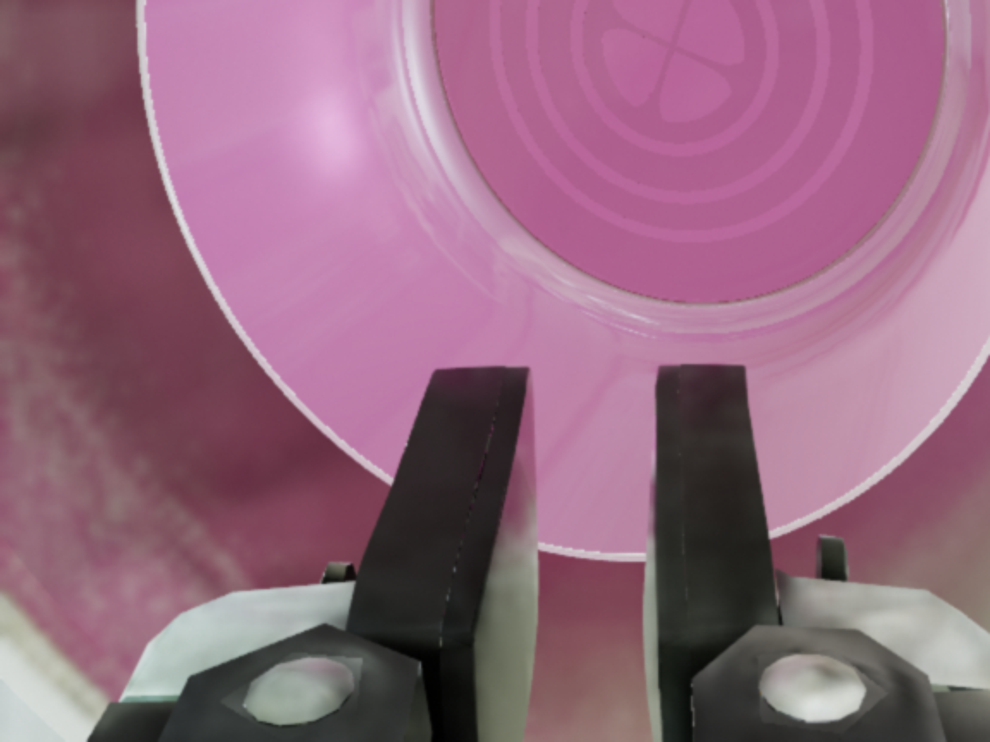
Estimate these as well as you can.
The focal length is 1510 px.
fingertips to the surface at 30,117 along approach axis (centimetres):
10.0
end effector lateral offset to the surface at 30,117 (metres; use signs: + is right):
-0.081
